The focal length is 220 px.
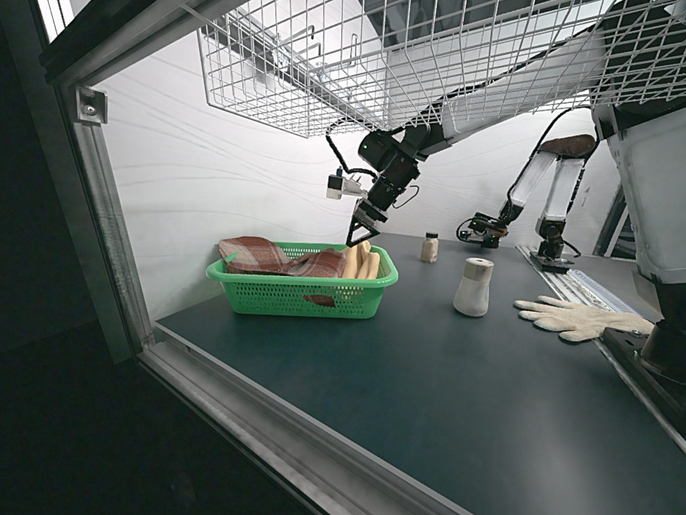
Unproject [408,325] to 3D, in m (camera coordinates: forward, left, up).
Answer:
(0.432, -0.126, -0.131)

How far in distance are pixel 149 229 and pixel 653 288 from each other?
76.8cm

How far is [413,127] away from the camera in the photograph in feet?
1.22

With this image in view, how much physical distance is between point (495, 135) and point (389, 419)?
1.26m

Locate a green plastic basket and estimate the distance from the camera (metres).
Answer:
[375,289], 0.409 metres

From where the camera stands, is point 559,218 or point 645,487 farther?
point 559,218

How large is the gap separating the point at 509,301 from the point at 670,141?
375 millimetres

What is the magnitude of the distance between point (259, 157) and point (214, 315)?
40.3cm

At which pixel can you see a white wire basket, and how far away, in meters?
(198, 31), 0.178 meters

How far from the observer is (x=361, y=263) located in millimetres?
595

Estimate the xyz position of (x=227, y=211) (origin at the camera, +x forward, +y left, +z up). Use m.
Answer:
(0.528, 0.280, 0.112)

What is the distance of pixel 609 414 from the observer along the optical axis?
270 mm

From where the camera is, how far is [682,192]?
251 mm

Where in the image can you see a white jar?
(467, 302)

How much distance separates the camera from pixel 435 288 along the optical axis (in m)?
0.59

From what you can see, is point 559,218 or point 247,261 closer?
point 247,261

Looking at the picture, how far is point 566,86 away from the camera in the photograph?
0.28m

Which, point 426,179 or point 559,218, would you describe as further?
point 426,179

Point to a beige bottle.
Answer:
(432, 248)

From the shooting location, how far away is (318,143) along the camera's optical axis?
30.30 inches

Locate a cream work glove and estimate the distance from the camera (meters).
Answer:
(575,321), 0.437 meters

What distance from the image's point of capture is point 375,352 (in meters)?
0.36
